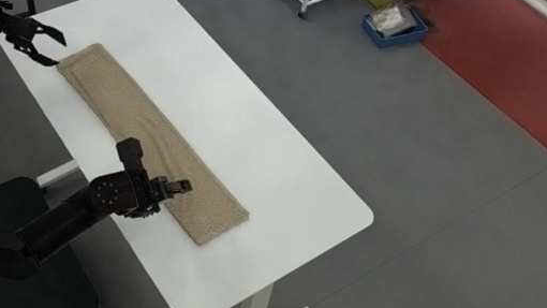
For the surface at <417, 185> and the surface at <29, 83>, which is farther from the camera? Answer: the surface at <417, 185>
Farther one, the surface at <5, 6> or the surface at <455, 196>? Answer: the surface at <455, 196>
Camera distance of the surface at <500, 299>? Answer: roughly 8.3 ft
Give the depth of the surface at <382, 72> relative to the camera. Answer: roughly 10.8 ft
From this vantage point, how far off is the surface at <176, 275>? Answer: roughly 5.0 ft
